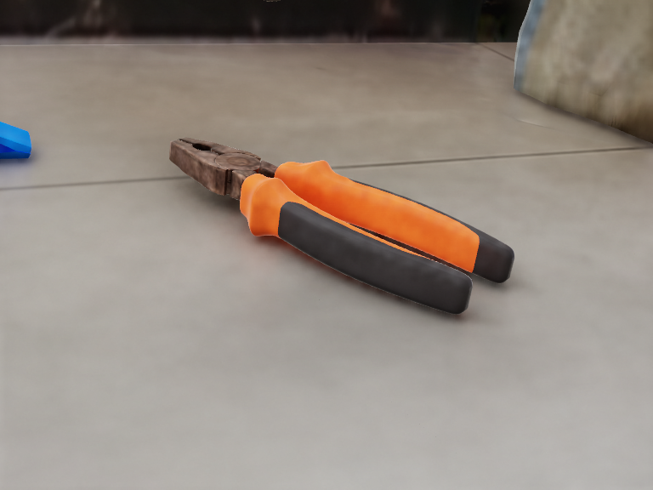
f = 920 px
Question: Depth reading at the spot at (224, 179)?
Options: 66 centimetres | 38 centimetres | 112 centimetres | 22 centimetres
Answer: 38 centimetres

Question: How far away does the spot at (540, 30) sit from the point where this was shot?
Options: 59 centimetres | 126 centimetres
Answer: 59 centimetres

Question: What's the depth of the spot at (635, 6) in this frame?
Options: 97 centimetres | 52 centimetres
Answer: 52 centimetres

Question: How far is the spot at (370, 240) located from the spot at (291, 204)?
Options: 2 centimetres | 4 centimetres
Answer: 4 centimetres

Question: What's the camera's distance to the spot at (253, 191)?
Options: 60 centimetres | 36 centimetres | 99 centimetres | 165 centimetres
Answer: 36 centimetres

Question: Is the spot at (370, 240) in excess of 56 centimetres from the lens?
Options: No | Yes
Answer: No

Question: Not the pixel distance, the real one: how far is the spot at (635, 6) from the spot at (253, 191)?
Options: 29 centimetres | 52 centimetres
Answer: 29 centimetres

